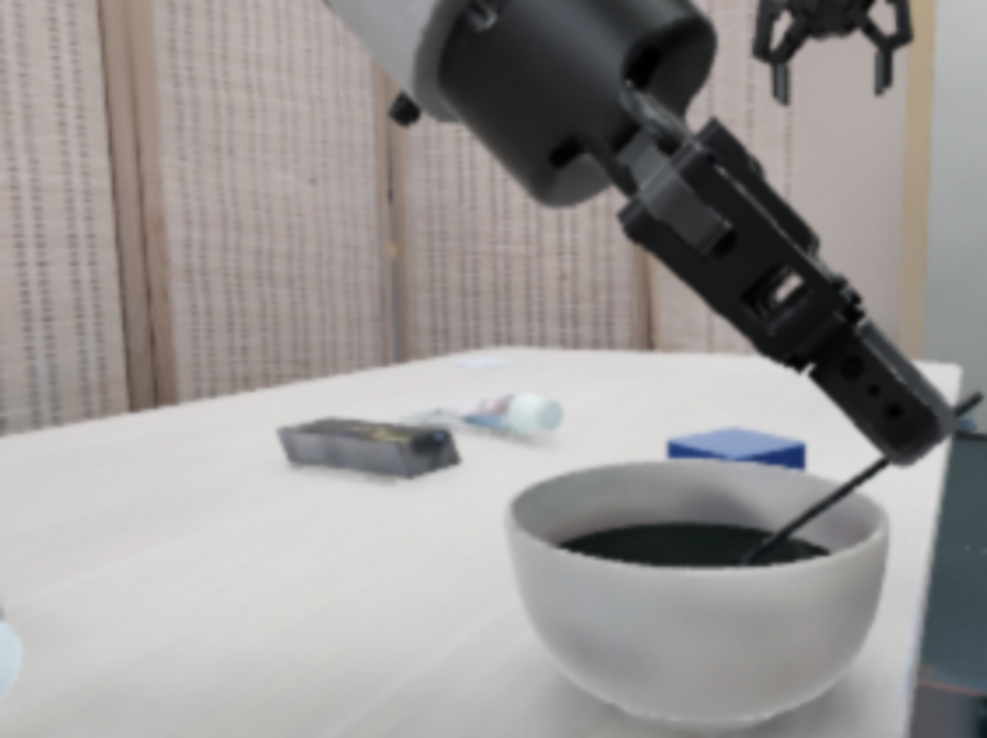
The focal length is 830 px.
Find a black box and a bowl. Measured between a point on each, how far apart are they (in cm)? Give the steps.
Black box: at (309, 442), depth ≈ 55.5 cm
Bowl: at (701, 641), depth ≈ 20.8 cm
Difference across the image ≈ 22.5 cm
Depth difference = 55.5 − 20.8 = 34.7 cm
Total distance = √(difference across the image² + depth difference²) = √(22.5² + 34.7²) = 41.4 cm
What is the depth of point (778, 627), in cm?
20.9
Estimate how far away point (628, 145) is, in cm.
21.7
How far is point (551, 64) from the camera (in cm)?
21.9
